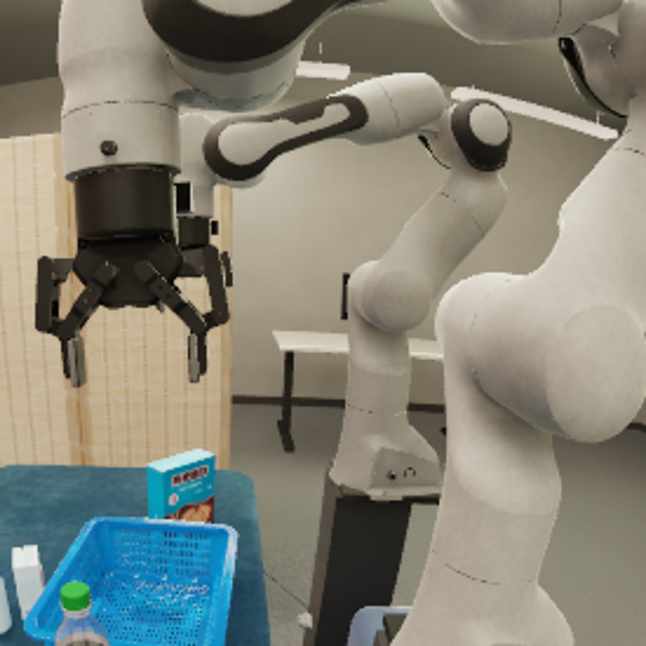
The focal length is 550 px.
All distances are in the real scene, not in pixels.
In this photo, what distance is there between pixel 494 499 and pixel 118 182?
14.41 inches

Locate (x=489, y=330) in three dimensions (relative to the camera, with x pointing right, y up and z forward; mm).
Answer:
(127, 0, 408)

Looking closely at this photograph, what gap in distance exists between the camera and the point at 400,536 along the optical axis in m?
0.928

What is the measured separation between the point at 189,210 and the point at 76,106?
0.134 metres

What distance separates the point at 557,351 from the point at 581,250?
0.103 m

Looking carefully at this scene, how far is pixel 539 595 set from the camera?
0.456 metres

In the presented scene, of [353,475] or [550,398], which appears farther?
[353,475]

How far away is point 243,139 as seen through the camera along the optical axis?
0.762 metres

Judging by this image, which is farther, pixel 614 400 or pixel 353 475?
pixel 353 475

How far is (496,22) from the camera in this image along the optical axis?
38.2cm

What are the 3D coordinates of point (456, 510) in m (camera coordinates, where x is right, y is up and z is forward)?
(0.119, -0.149, 0.439)

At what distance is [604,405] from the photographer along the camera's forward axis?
32.6 cm

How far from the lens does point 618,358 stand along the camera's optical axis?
12.71 inches

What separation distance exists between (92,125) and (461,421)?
36.8cm

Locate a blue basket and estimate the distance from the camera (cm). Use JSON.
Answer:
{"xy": [38, 614], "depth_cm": 55.5}

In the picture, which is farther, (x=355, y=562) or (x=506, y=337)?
(x=355, y=562)

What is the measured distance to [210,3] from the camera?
0.870 ft

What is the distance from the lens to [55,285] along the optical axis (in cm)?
38.8
